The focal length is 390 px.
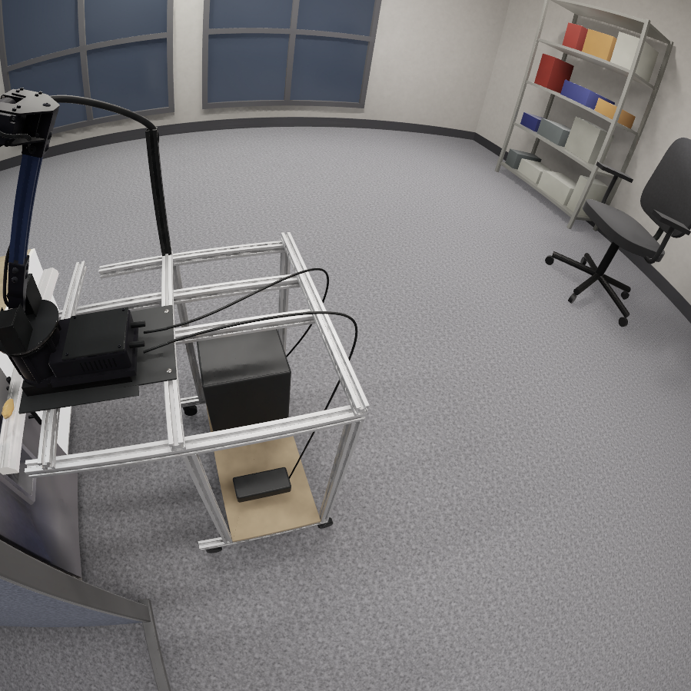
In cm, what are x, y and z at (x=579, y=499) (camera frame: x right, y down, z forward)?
(81.2, 52.3, 111.2)

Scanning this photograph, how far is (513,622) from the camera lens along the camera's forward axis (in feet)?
2.700

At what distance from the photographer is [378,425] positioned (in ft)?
4.023

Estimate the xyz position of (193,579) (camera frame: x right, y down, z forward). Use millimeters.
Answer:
(-379, 591, 812)

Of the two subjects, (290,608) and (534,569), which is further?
(534,569)

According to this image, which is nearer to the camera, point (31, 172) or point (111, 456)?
point (31, 172)

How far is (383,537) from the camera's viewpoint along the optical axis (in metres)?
0.974

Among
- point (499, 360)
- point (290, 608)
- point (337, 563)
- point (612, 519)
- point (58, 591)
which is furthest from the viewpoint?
point (499, 360)

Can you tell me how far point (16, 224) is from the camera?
1.015 ft

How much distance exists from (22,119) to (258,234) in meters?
1.699

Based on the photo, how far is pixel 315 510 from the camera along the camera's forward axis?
91.8cm

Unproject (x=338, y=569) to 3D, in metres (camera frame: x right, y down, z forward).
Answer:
(-0.014, 0.578, 0.896)

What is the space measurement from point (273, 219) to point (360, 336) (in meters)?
0.940

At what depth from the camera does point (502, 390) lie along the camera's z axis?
1405 mm

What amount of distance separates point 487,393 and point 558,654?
94.0cm

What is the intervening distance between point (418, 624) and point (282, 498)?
491 mm

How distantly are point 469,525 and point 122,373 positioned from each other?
0.993 meters

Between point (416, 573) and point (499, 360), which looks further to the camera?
point (499, 360)

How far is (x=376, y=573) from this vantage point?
0.901 m

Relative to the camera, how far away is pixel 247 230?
1.906 metres

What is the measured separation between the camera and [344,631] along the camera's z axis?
0.784m

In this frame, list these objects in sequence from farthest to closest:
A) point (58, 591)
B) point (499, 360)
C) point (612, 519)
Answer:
point (499, 360)
point (612, 519)
point (58, 591)

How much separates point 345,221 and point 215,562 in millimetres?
1778
